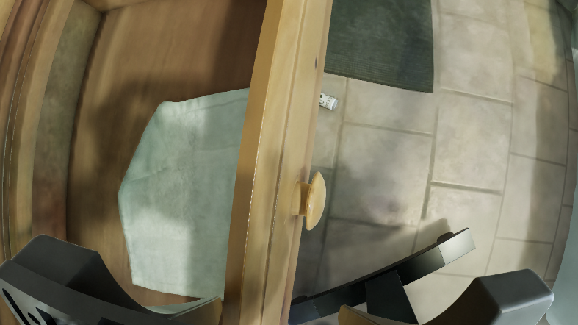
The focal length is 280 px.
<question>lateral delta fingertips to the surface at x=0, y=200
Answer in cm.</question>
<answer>left: 23.1 centimetres</answer>
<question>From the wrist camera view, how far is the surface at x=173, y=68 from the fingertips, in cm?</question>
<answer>30.0 centimetres</answer>
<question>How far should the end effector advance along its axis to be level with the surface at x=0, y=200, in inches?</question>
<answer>0.5 inches</answer>
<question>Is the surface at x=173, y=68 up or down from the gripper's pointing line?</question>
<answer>up</answer>
